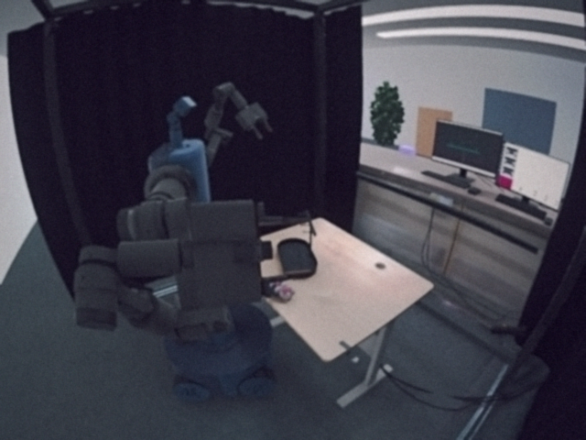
farther from camera: the keyboard near 460,183 than the screen near 555,169? Answer yes or no.
Answer: yes
Say the depth of the spot at 365,303. Measure in feet.
Answer: 3.3
The black oval tray near 293,249: less than 3 ft from camera? Answer yes or no.
Answer: no
I'd like the distance from the camera to the spot at 135,47. Measure in feet.
Answer: 4.5
Give the depth of the spot at 133,321 relative to the camera. Measure in feet.
Answer: 1.4
The spot at 133,321 is how far from the black oval tray near 293,249, in feet?
Answer: 3.2
What is the depth value of the spot at 576,170, in feet?
Answer: 2.8
